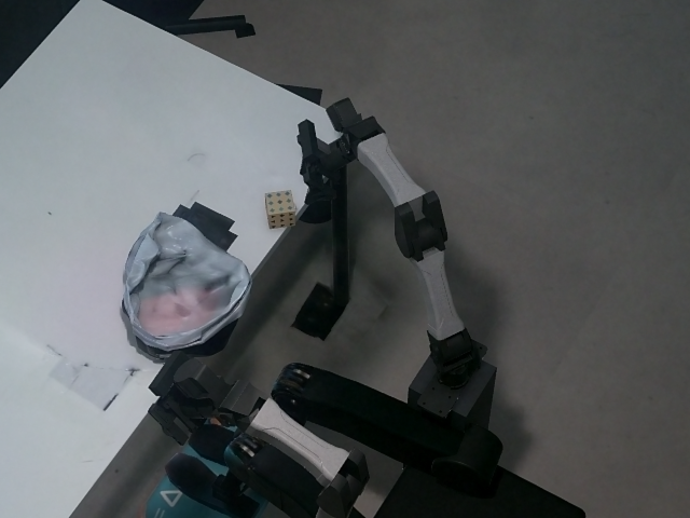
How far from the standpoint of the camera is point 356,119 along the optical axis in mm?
3863

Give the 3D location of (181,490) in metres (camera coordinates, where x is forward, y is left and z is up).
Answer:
(4.470, 0.395, -0.560)

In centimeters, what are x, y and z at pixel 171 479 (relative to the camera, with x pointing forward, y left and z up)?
(448.7, 42.0, -53.6)

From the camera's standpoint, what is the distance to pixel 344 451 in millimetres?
3339

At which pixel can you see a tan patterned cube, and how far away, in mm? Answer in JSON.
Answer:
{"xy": [277, 205], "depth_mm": 4020}

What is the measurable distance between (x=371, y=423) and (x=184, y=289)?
497 mm

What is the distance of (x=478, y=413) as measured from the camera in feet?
13.17

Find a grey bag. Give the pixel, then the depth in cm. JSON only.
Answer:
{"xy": [176, 292], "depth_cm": 394.3}

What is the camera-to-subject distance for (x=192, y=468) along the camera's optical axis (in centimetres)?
450.2

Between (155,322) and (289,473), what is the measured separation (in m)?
0.43

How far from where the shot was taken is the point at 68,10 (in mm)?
4651

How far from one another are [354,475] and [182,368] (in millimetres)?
369

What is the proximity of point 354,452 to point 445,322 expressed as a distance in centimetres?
55.8

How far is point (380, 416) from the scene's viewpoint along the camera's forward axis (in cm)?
400.6

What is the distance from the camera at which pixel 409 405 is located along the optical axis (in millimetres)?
4005

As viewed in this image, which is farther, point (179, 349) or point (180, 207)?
point (180, 207)

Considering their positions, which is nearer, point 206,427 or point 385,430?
point 385,430

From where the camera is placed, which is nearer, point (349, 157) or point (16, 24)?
point (349, 157)

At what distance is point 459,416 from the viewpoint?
154.15 inches
